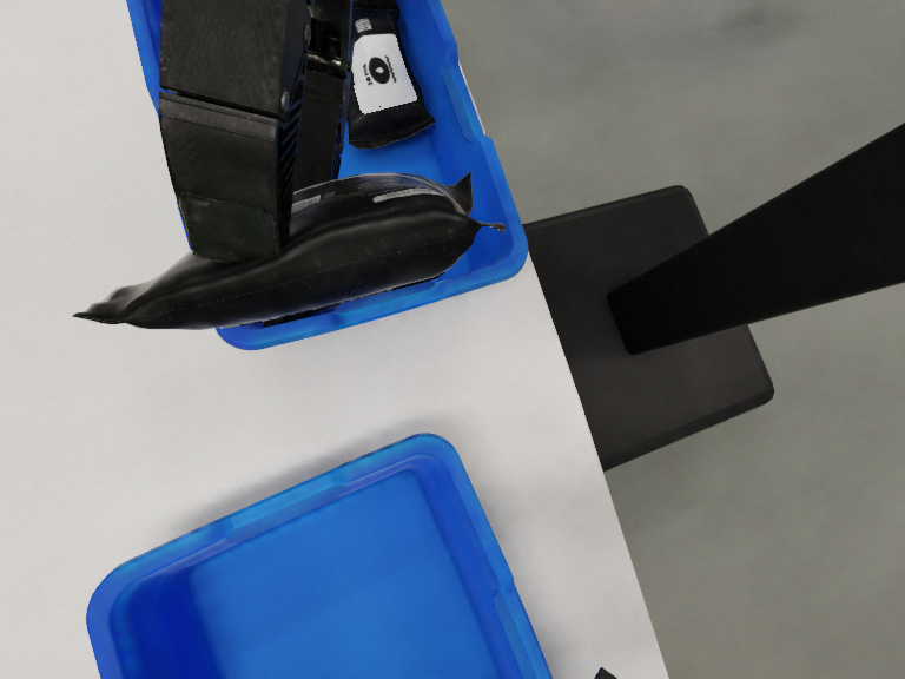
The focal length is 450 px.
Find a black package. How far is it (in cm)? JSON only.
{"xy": [376, 226], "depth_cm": 13.1}
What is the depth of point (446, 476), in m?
0.318
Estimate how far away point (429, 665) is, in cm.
35.3
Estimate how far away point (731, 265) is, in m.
0.659
